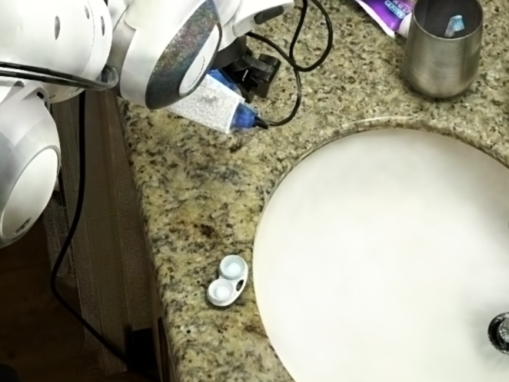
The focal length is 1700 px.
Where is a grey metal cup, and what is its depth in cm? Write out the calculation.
Position in the image: (444, 73)
Opposite edges: (406, 37), (481, 46)
Span in the image = √((481 - 406)² + (46 - 37)²) = 76 px
Real span ≈ 8.3 cm
Depth = focal length × real span / span in the image = 1700 × 8.3 / 76 = 185.7 cm
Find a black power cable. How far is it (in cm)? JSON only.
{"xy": [125, 360], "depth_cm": 263.4}
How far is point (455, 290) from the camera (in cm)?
196.6
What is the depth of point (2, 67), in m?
1.15
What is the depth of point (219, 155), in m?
1.88
